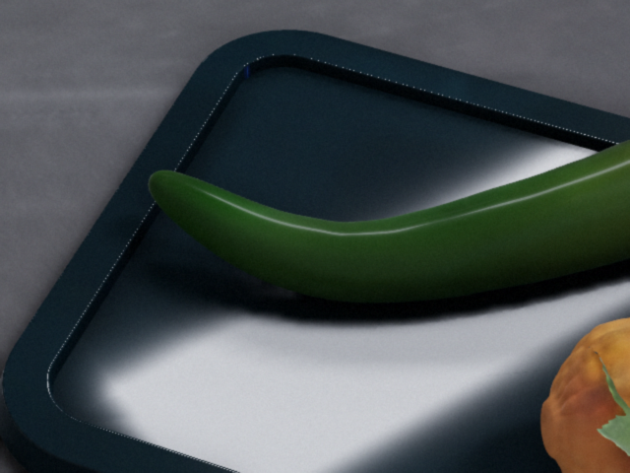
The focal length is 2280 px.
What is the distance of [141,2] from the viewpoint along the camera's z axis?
0.642 meters

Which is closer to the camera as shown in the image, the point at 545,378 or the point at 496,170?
the point at 545,378

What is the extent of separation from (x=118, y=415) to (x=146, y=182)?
7.4 cm

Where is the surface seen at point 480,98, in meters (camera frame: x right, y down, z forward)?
(0.044, -0.037, 0.605)

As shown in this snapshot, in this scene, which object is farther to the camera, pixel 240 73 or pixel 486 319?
pixel 240 73

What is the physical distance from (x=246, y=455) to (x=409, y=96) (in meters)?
0.130

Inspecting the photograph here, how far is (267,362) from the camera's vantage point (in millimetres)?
541

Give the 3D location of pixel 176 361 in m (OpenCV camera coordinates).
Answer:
(-0.033, 0.029, 0.540)

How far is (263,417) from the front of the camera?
52.9 centimetres

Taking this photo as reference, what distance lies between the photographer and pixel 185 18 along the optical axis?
2.092 ft

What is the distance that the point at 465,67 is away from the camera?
0.626 meters

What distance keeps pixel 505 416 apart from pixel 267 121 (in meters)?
0.115

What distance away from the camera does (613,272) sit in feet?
1.856

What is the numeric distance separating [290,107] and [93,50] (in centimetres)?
6.1

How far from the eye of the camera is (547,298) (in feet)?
1.833

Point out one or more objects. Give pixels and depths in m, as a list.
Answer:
- green pepper (460, 248): 0.541 m

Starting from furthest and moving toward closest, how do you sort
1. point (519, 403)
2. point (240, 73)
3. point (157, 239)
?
point (240, 73)
point (157, 239)
point (519, 403)

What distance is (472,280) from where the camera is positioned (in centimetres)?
54.4
